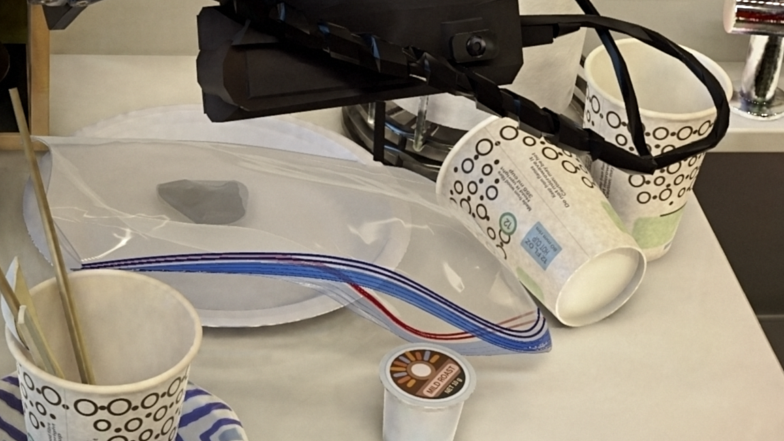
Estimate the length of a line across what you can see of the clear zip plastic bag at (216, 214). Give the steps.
True size ≈ 26.2 cm
Edge pixels: (48, 178), (518, 280)
Apparent size = √((518 − 48)² + (280 − 178)²) = 481 px
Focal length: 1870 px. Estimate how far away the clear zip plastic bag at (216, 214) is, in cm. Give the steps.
Distance = focal length × true size ÷ apparent size = 1870 × 26.2 ÷ 481 = 101.9 cm
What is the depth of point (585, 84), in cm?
128.2
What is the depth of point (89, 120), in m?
1.208
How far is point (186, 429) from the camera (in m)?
0.951
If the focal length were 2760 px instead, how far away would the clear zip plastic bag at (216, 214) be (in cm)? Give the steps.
Distance = focal length × true size ÷ apparent size = 2760 × 26.2 ÷ 481 = 150.3 cm
